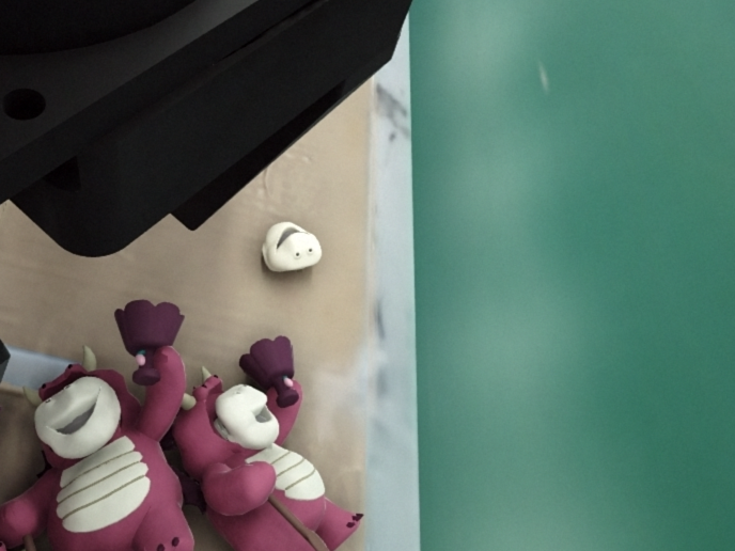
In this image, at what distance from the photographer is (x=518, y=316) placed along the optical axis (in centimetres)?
39.3

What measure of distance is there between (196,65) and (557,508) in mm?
307

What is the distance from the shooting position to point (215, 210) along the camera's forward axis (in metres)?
0.167

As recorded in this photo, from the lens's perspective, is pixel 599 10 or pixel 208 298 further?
pixel 599 10

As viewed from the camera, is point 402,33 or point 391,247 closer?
point 391,247

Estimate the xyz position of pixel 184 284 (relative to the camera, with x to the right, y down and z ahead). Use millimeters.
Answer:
(-78, 4, 307)

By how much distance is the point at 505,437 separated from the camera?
34.8 cm

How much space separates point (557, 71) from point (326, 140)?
9.30 inches

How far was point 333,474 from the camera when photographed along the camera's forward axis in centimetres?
29.3

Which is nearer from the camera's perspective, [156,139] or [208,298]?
[156,139]

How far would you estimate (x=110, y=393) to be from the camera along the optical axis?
0.235 meters

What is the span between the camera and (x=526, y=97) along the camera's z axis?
0.509 meters

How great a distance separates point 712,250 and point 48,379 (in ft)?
1.417

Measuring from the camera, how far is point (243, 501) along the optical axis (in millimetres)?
221

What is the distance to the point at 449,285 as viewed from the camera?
0.382 m

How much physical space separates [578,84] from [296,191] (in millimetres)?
284

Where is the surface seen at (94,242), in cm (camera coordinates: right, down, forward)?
(-3.4, -0.4, 8.9)
